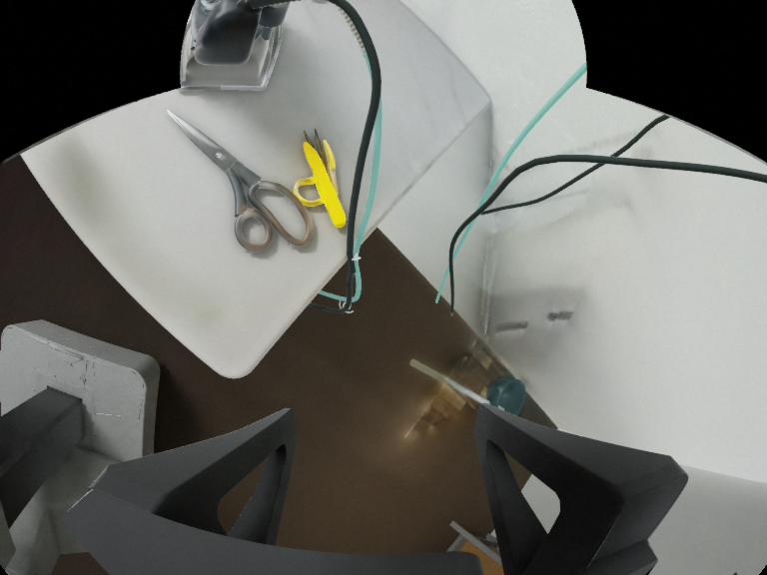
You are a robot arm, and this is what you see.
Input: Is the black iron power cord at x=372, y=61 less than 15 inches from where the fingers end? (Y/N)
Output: Y.
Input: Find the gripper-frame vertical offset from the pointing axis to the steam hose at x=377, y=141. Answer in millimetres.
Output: Up: 141 millimetres.
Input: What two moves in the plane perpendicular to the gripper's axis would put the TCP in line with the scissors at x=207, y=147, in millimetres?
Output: Left: 192 millimetres and up: 153 millimetres.
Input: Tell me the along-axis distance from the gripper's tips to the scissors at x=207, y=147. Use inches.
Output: 8.9 inches.
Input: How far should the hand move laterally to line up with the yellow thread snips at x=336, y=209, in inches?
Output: Left: 2.1 inches.
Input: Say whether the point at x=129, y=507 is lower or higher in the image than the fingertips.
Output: Lower.
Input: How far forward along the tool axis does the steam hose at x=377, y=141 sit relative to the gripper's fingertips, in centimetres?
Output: 21.4 centimetres.
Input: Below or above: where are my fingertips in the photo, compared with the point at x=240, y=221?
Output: Below.
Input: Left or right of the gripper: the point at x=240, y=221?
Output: Left.
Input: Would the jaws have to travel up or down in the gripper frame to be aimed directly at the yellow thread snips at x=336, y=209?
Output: Up.
